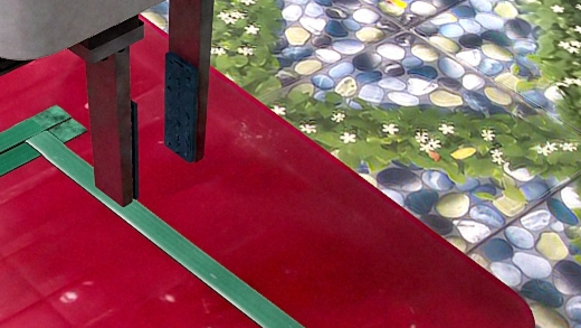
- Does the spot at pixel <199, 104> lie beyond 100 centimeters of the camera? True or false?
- false
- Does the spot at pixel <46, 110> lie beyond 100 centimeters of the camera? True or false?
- false
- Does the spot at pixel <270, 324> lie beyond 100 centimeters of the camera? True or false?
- false
